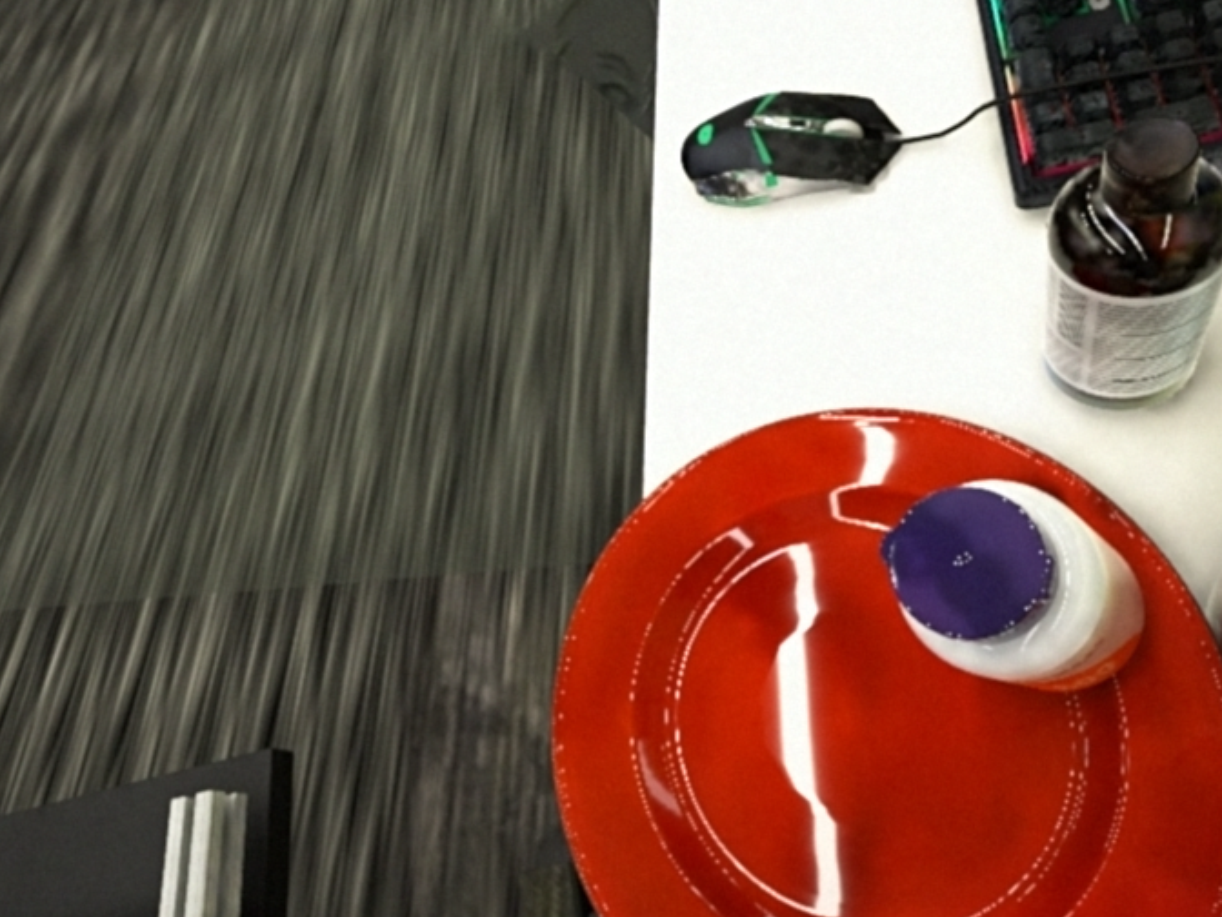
Q: i need the depth for the black mouse at (815, 141)
In inches, please.
A: 18.8 in
Q: Test: the black mouse at (815, 141) width greater than 4 in? Yes or no?
A: No
